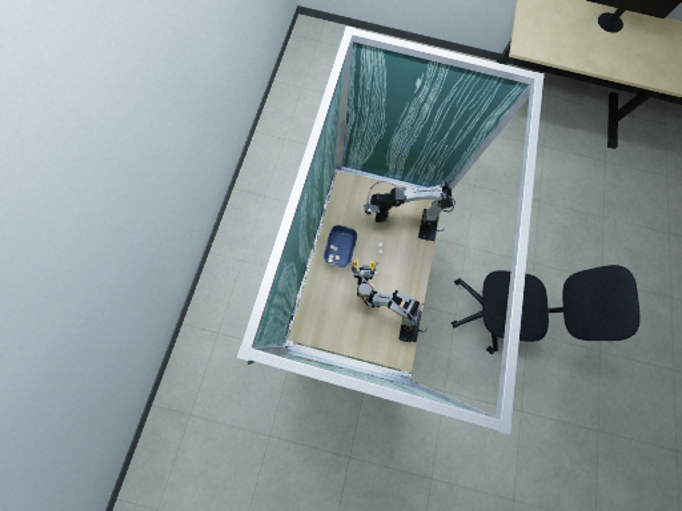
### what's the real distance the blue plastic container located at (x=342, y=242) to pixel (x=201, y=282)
About 1.34m

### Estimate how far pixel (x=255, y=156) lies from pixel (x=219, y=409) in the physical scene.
About 2.10m

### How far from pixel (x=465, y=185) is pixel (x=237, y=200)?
About 2.05m

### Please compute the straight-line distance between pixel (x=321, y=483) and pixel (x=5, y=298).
About 2.12m

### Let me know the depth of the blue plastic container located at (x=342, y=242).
About 1.95m

